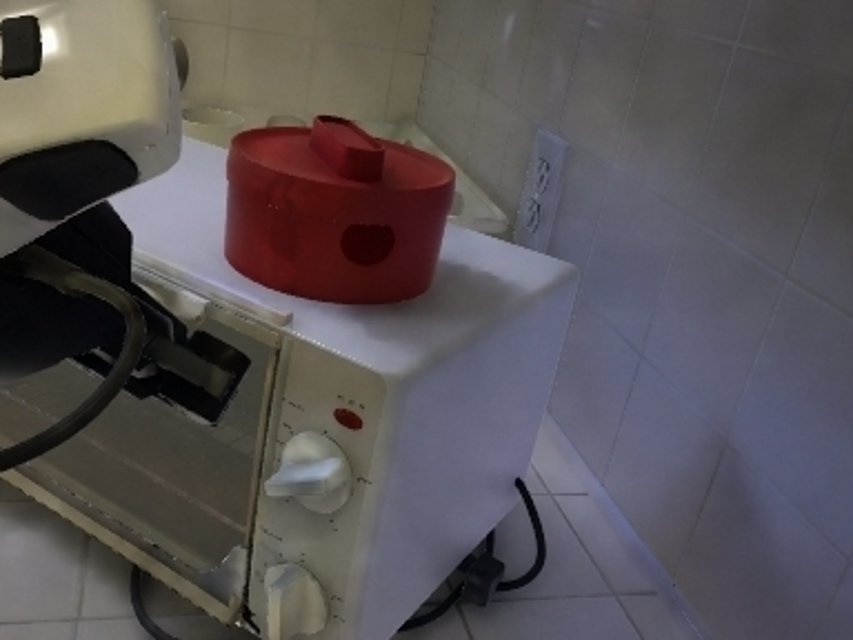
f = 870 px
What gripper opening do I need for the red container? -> Around 113mm, I'd say.
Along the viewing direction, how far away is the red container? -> The red container sits about 409mm away.
